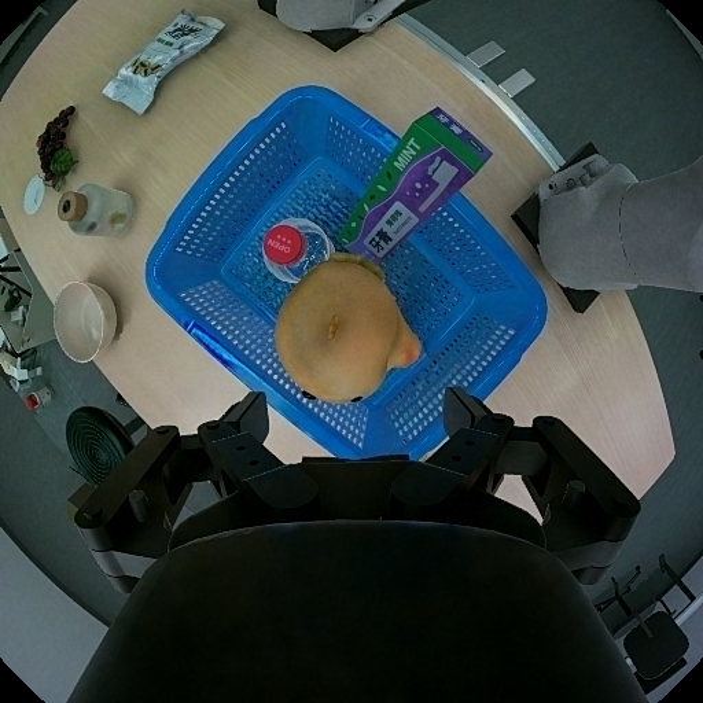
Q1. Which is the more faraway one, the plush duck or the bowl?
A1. bowl

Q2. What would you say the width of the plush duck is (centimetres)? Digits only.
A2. 8.2

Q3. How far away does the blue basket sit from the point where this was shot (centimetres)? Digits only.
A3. 24.3

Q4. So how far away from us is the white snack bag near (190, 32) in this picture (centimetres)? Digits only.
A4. 26.0

